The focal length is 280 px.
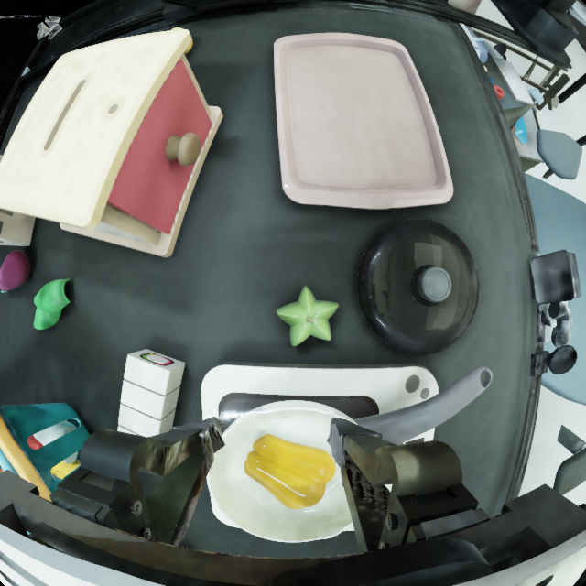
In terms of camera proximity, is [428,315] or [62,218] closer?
[62,218]

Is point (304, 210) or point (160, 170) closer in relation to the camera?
point (160, 170)

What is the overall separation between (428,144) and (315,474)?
0.960ft

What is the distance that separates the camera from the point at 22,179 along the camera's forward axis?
12.1 cm

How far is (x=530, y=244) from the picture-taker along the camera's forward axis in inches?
8.73

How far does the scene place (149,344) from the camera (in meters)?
0.225

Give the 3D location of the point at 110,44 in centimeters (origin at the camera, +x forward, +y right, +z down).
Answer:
(12.4, -14.0, -19.1)

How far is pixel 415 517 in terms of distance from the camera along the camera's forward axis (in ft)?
0.146

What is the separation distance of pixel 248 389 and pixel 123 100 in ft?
0.680

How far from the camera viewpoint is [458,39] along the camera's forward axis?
0.233 meters

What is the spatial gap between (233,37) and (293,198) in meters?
0.246

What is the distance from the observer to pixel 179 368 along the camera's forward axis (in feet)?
0.691

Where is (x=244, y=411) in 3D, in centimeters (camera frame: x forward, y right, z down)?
(18.7, -3.4, 8.4)

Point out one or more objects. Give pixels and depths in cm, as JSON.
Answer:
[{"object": "green star", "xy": [309, 320], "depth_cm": 19.1}, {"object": "green toy vegetable", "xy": [48, 299], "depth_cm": 21.1}, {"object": "box", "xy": [80, 156], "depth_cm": 12.0}, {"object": "black round pot lid", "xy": [438, 307], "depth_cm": 20.7}, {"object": "white segmented block", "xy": [133, 417], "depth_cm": 18.9}, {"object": "pink rectangular board", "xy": [331, 127], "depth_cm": 22.6}]

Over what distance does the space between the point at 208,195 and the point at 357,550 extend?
1.284 feet

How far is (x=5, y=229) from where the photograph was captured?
0.186 metres

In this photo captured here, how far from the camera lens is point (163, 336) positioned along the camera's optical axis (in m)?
0.225
